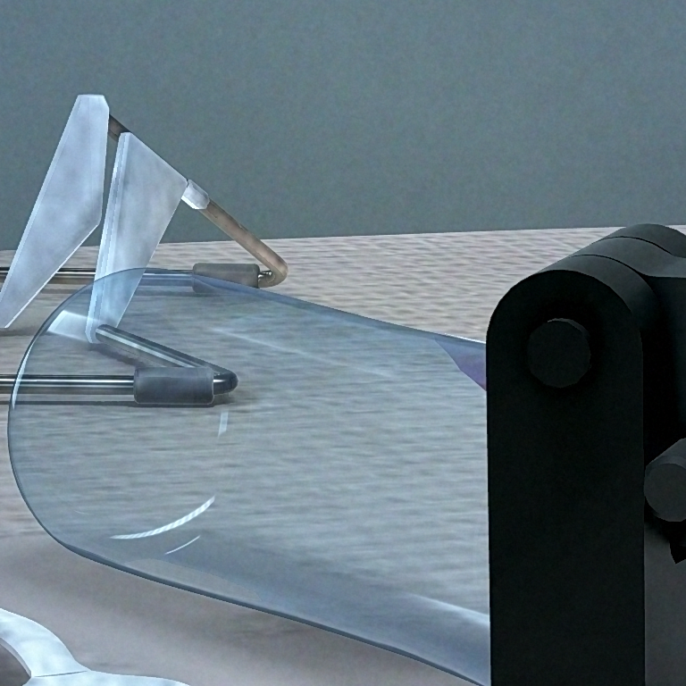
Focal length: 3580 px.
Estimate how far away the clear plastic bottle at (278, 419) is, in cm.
64.7
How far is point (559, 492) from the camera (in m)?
0.264
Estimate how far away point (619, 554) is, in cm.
26.3
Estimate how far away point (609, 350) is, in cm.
26.1
